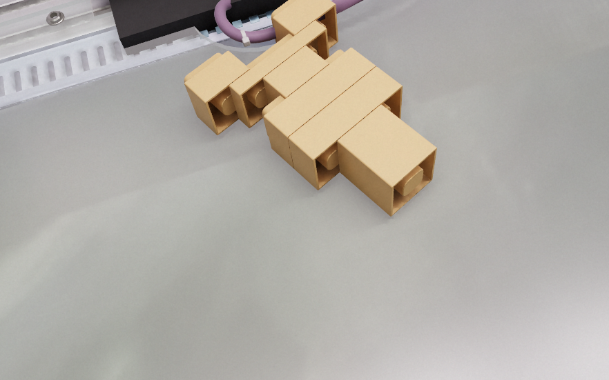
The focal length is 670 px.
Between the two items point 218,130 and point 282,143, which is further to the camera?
point 218,130

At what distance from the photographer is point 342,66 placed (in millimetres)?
361

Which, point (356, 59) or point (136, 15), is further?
point (136, 15)

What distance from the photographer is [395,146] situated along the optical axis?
33.3 centimetres

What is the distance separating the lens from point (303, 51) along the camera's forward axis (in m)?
0.368

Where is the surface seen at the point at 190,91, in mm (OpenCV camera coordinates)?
(-61, -53, 365)

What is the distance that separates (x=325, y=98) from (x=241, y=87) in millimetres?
46

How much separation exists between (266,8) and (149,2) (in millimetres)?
74

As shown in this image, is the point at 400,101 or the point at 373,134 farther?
the point at 400,101

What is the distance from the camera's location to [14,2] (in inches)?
18.25

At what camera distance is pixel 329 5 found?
0.383 meters

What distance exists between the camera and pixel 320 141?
13.34 inches

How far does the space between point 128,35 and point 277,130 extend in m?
0.135

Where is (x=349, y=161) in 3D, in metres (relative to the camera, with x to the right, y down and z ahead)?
(0.023, -0.015, 0.342)

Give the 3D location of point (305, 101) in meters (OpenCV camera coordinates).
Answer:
(0.001, -0.046, 0.352)

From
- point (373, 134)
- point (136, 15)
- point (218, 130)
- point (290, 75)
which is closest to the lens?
point (373, 134)

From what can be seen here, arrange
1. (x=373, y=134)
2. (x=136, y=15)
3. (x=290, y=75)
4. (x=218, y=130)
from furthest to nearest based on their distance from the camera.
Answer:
(x=136, y=15) > (x=218, y=130) > (x=290, y=75) > (x=373, y=134)

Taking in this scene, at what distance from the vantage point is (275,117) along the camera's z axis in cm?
34.8

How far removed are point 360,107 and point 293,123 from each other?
3.6 cm

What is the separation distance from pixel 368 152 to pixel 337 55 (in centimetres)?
6.6

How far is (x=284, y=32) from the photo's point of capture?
383 mm

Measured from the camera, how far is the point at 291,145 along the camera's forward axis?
0.345 meters

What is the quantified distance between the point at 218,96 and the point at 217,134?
0.025 m
